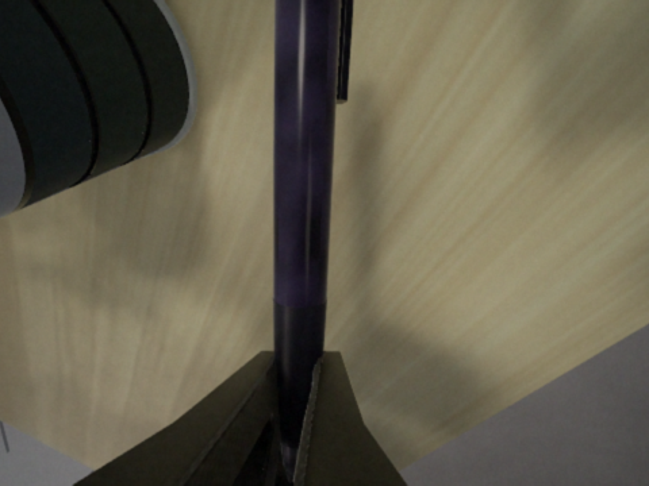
Is the separation between the dark blue pen at (298, 69) and the camera under 5 inches? Write 1 for yes and 0 for no.
Answer: 1
Give me the depth of the spot at (321, 60). Tell me briefly.
Answer: It's about 2.6 inches away.
Distance of the spot at (303, 83) from the lens? Tell me briefly.
Answer: Roughly 2.6 inches.
The dark blue pen at (298, 69) is how far from the spot at (303, 83)? Tell me briefly.
Answer: About 0.1 inches apart.
how far away is the spot at (299, 303) from the camera in this shot
Tell me briefly.
Answer: 3.0 inches from the camera.
